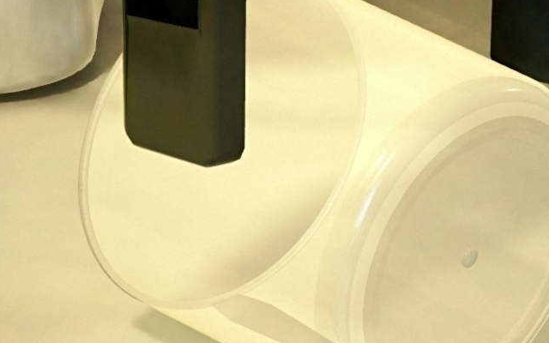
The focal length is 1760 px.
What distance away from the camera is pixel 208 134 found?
0.878ft

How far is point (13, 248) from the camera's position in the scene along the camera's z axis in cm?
35.4

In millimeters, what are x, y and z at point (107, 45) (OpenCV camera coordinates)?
(-45, -34, 472)

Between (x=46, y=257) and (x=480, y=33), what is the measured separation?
0.172 m

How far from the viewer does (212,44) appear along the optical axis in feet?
0.865

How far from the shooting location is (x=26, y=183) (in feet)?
1.262

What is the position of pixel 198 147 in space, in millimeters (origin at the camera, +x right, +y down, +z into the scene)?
(-12, -4, 269)

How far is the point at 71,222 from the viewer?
0.366 metres

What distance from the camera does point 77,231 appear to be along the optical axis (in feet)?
1.186

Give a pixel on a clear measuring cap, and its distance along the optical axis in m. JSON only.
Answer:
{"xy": [389, 237], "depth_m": 0.263}

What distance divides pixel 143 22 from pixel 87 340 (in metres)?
0.071

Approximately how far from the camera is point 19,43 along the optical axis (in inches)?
16.73

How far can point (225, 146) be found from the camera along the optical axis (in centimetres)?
26.9

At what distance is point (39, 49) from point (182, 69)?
0.165m
